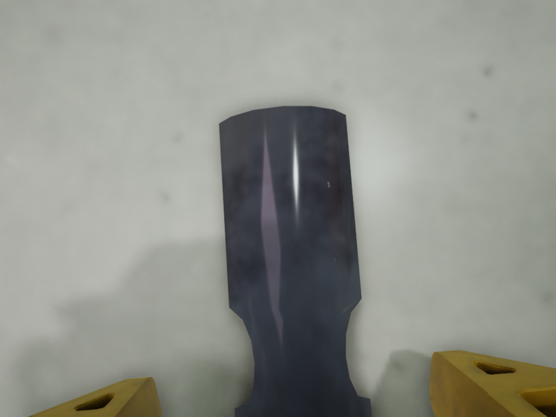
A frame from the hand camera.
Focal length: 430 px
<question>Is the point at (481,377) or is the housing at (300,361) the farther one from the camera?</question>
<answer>the housing at (300,361)</answer>
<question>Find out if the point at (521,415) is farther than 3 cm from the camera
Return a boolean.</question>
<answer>true</answer>
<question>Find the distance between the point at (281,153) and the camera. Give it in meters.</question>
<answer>0.101 m</answer>
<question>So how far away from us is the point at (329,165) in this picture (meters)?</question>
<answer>0.104 m</answer>
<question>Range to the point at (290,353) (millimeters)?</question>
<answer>97 mm</answer>
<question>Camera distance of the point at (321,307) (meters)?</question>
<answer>0.098 m</answer>
